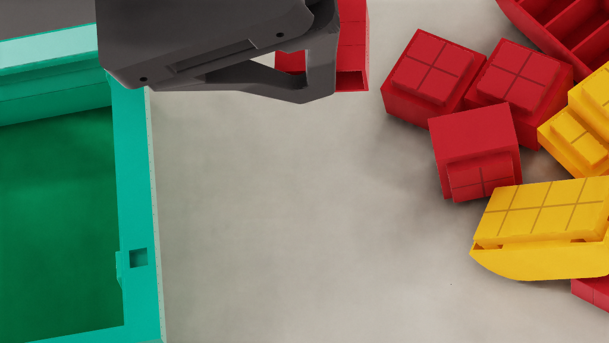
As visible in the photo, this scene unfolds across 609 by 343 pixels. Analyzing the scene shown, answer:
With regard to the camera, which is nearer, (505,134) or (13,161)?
(505,134)

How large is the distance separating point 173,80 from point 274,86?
52 millimetres

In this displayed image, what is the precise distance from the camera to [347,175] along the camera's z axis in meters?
0.660

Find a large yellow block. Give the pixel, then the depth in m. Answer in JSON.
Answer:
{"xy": [537, 238], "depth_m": 0.595}

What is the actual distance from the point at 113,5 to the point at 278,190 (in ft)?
0.607

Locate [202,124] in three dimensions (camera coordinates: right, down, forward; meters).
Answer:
(-0.043, -0.020, 0.684)

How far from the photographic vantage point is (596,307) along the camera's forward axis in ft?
2.014

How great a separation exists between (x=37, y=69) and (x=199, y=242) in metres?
0.101

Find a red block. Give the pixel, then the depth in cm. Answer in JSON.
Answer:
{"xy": [481, 168], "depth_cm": 61.9}

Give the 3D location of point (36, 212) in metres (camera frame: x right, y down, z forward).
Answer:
(-0.111, 0.017, 0.674)

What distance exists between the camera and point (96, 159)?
0.681 metres

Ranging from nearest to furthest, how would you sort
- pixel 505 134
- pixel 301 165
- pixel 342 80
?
pixel 342 80, pixel 505 134, pixel 301 165

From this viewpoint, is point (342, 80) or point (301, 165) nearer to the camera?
point (342, 80)

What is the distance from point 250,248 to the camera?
651 millimetres

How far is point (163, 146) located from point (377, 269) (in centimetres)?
11.0

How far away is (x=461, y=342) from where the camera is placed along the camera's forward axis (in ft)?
2.023

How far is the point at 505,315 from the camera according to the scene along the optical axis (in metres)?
0.619

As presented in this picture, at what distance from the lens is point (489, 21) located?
684 mm

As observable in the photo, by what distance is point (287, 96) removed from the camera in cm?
56.4
